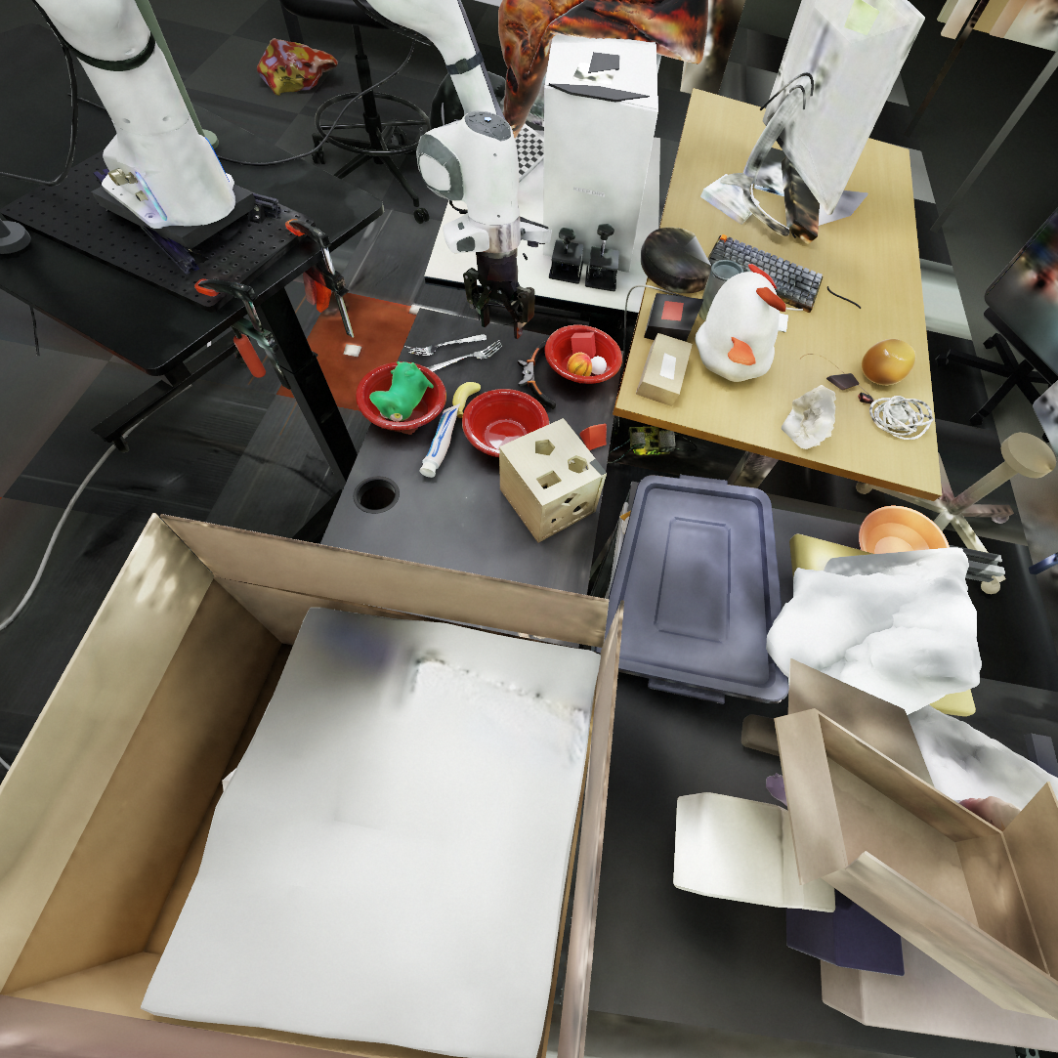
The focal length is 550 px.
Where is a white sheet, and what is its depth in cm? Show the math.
Location: (438, 812)
Opposite edges: (216, 806), (568, 860)
Size in pixels = sqrt((568 - 216)^2 + (860 - 806)^2) = 356 px
Physical size ≈ 36.9 cm
Distance from the camera = focal length * physical size / size in pixels = 550 * 36.9 / 356 = 57.0 cm
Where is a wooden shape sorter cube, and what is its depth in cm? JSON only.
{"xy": [526, 468], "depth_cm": 97.7}
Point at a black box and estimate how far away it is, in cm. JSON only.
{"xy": [676, 325], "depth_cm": 129.8}
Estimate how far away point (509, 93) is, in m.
1.439
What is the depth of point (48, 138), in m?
1.117
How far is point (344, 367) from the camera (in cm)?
211.1
